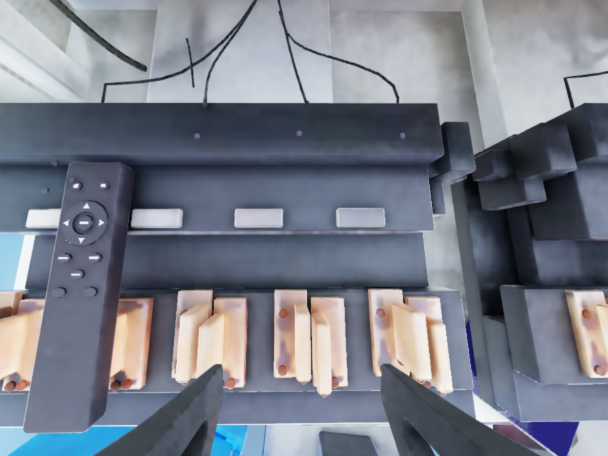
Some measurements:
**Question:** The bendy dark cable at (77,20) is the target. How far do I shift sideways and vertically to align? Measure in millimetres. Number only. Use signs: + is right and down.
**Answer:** (-221, -247)

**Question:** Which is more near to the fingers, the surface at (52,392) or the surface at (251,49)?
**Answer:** surface at (52,392)

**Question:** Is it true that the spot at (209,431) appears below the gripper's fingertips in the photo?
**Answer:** Yes

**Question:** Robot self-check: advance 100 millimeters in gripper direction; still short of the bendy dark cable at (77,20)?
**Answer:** Yes

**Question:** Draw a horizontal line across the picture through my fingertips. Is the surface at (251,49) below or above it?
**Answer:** Above

